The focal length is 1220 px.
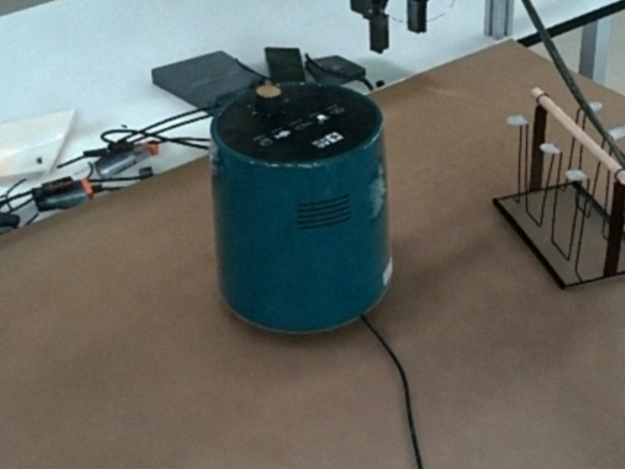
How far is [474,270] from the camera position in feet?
5.485

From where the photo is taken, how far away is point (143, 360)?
5.053 ft

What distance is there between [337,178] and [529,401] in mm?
349

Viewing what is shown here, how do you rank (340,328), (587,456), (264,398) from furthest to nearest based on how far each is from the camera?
(340,328) → (264,398) → (587,456)

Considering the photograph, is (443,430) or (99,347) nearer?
(443,430)

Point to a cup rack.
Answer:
[595, 236]

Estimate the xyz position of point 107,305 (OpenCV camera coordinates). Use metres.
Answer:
(-0.277, 0.095, 1.638)

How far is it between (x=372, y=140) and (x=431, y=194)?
396 mm

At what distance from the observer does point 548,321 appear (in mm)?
1575

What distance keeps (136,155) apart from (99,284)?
0.342 meters

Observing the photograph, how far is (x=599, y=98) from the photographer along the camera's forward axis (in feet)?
6.756

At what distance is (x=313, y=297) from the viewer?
4.962 ft

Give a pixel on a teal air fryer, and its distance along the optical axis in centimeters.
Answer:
[308, 273], 149.2 centimeters

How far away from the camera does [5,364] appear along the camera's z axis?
1.543 m

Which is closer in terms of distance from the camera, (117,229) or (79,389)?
(79,389)

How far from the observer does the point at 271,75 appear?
2116 millimetres

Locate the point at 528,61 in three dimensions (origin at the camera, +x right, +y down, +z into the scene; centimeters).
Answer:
(38.7, -31.0, 218.1)

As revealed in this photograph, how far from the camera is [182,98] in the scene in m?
2.130

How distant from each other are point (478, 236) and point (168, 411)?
536mm

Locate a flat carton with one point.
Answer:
(38, 147)
